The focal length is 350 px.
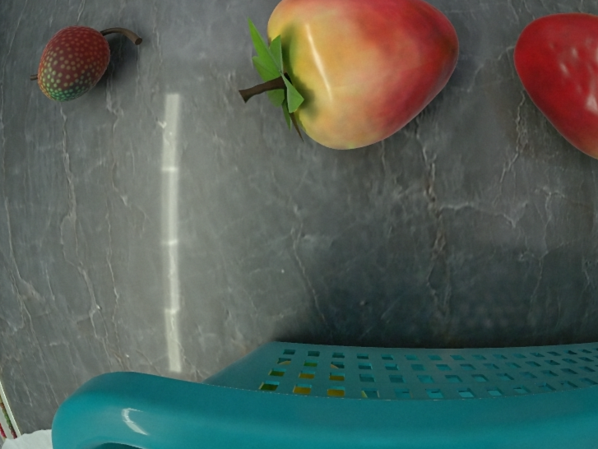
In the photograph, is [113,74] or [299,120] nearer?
[299,120]

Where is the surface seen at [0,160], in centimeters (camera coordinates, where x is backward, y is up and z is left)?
(-17.6, 5.1, 20.8)

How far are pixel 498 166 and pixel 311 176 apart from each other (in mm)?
87

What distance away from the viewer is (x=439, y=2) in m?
0.132

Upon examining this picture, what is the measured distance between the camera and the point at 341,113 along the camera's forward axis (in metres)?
0.098

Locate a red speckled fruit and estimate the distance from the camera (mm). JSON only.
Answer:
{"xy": [72, 46], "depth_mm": 123}

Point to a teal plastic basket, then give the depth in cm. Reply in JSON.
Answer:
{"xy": [498, 442], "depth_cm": 4.5}

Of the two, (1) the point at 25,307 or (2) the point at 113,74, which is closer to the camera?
(2) the point at 113,74

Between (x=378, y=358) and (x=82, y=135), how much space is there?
190mm

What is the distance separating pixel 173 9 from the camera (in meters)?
0.148

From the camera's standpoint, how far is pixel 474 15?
131 millimetres

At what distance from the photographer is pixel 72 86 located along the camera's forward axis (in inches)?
5.14

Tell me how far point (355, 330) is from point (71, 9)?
0.830ft

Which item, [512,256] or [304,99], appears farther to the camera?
[512,256]

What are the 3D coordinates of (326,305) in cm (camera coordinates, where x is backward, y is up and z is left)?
(-15.7, -3.8, -1.3)

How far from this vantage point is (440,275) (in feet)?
0.488

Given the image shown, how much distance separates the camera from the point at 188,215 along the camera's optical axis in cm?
16.1

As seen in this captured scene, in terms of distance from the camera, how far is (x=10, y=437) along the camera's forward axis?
0.230m

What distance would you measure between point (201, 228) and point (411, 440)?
13.5 centimetres
